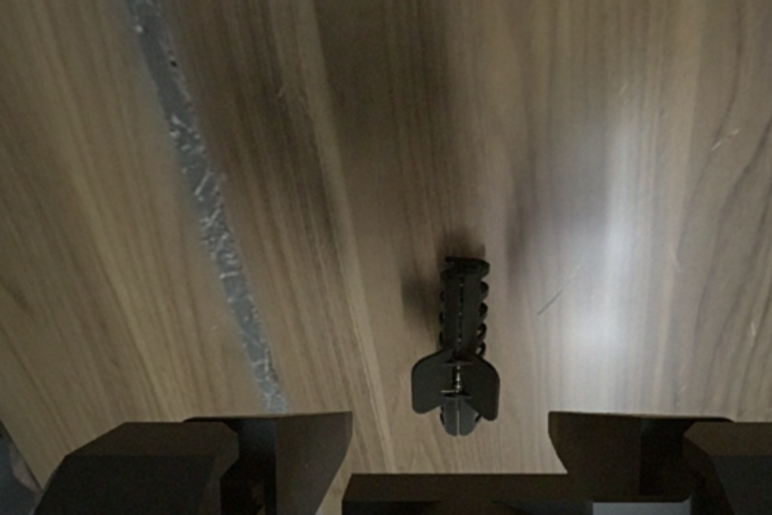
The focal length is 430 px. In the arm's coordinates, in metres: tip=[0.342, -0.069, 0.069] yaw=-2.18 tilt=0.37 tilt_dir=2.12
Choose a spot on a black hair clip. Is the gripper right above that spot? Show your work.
Black hair clip: at (435, 376)
Where the gripper would land: (460, 365)
Offset right in the picture ≈ -0.011 m
Offset up in the picture ≈ -0.003 m
Picture right, in the arm's axes = (cos(yaw), sin(yaw)) = (cos(-2.18), sin(-2.18)) = (-0.572, -0.820)
Picture up, in the arm's axes = (-sin(yaw), cos(yaw)) = (0.820, -0.572)
Move = offset right * picture right + offset up * picture up = -0.011 * (-0.572, -0.820) + (-0.003) * (0.820, -0.572) = (0.004, 0.011) m
Target = tip + move = (0.342, -0.069) + (0.004, 0.011) = (0.346, -0.058) m
Distance to move = sqrt(0.004^2 + 0.011^2) = 0.012 m
Lined up (within 0.02 m)? 0.012 < 0.02, so yes
